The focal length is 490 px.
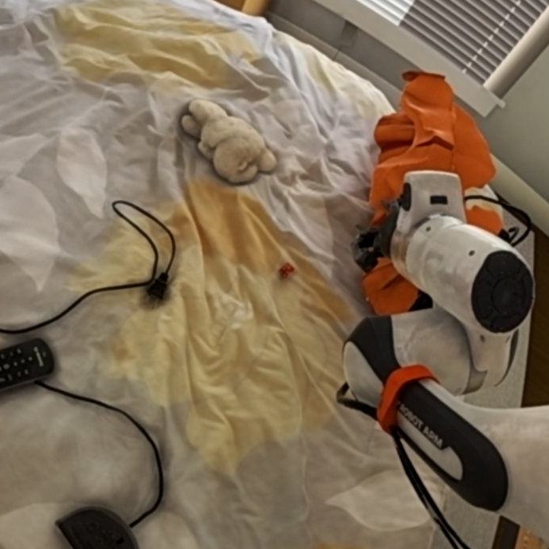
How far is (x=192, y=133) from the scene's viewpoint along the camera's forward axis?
33.30 inches

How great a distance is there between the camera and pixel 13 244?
618 millimetres

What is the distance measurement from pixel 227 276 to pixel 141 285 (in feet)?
0.443

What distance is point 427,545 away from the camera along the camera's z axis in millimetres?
606

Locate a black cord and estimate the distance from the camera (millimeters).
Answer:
(157,290), 657 millimeters

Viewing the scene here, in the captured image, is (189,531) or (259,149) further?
(259,149)

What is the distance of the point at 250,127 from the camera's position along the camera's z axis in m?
0.832

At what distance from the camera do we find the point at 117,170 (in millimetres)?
760

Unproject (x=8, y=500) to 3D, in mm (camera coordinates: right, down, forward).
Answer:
(-292, 248, 447)

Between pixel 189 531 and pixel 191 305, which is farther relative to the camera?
pixel 191 305

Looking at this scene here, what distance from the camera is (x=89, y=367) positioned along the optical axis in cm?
57.5

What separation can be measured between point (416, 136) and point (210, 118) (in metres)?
0.354

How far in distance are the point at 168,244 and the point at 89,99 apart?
1.146 feet

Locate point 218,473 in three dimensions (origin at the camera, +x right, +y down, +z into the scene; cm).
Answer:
(-6.4, 23.8, 55.3)

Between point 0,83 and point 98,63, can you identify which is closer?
point 0,83

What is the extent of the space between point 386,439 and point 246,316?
0.267 m

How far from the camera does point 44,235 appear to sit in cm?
64.6

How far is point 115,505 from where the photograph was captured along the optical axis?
0.488m
